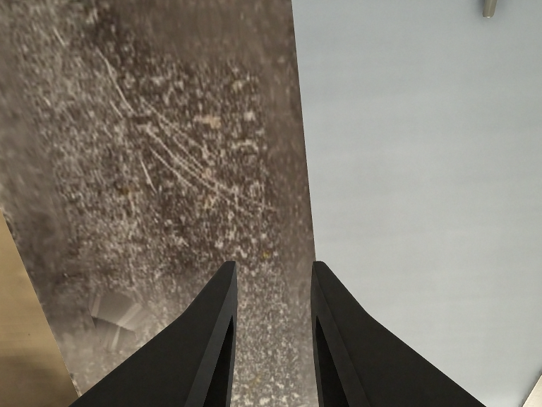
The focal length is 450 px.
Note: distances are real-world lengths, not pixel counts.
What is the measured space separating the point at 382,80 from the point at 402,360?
156 millimetres

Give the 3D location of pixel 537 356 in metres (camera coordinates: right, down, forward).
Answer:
(0.171, 0.098, 0.288)

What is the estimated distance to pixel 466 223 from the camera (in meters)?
0.24

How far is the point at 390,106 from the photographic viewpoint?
0.21 metres

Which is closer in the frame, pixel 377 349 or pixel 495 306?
pixel 377 349

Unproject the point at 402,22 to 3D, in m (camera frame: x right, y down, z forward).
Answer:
(0.056, -0.077, 0.191)

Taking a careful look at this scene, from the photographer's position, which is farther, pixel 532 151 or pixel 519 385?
pixel 519 385

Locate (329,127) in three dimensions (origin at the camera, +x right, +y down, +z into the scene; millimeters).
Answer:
(28, -36, 213)

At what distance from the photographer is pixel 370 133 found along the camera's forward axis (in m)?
0.21

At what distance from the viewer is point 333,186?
0.23m

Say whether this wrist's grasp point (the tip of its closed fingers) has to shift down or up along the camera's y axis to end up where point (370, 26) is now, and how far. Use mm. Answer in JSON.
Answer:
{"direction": "up", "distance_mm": 97}

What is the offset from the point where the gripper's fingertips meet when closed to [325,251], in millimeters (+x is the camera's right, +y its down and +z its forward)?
(29, 5, 121)

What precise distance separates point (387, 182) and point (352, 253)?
4.6 cm

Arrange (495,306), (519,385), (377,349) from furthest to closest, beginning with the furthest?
(519,385) > (495,306) > (377,349)

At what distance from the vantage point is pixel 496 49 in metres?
0.20

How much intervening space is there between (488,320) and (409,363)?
233mm

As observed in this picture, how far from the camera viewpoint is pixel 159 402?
0.206 feet

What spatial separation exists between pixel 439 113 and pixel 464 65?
0.076 ft

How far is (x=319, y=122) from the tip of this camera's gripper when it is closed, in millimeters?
106

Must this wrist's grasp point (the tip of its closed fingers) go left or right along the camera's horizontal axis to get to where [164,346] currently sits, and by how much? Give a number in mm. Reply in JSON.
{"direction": "left", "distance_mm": 19}

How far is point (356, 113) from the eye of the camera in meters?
0.21

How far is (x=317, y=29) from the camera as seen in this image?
192 mm

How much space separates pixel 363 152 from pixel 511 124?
0.07 m

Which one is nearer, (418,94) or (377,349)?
(377,349)

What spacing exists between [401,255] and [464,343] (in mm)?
83

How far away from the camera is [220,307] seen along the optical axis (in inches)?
3.67

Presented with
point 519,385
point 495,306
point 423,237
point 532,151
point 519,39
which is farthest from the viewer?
point 519,385
